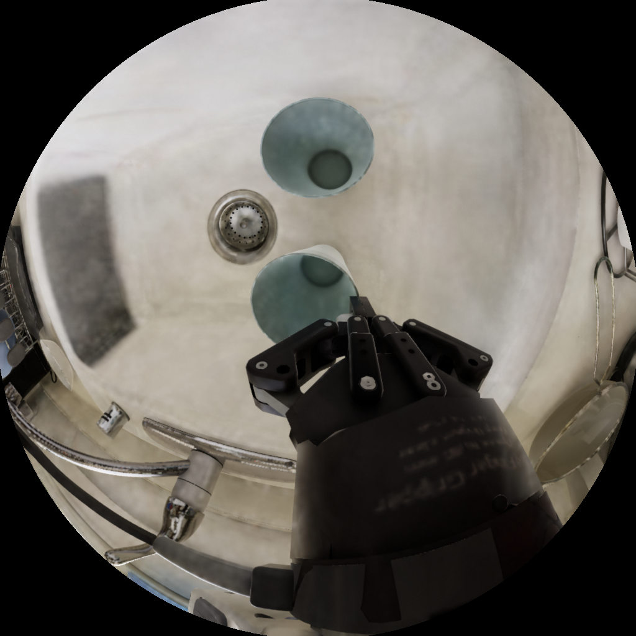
the surface at (309,71) to the chrome faucet at pixel (281,469) straight line = 41.8 cm
the surface at (465,320) to the metal sink strainer at pixel (245,219) straight line = 32.6 cm
the surface at (503,235) to the faucet spout at pixel (176,469) straight line = 36.1 cm
the surface at (165,120) to the light blue cup at pixel (323,141) straight line = 22.6 cm
the surface at (417,117) to the surface at (244,557) straight line = 63.1 cm
depth at the chrome faucet at pixel (281,469) = 19.9 cm
range to the light blue cup at pixel (323,141) = 19.8 cm
